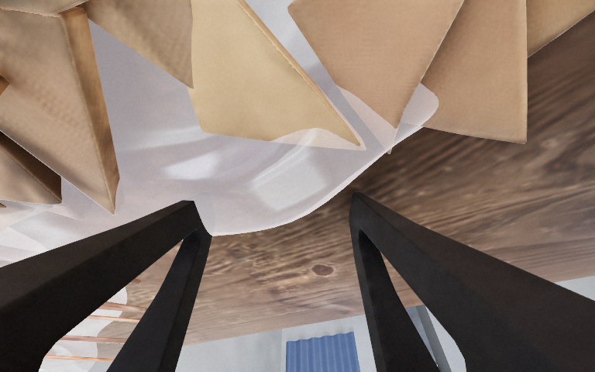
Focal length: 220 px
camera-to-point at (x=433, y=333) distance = 42 cm.
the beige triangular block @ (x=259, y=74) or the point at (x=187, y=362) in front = The beige triangular block @ (x=259, y=74).
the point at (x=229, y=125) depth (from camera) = 6 cm.
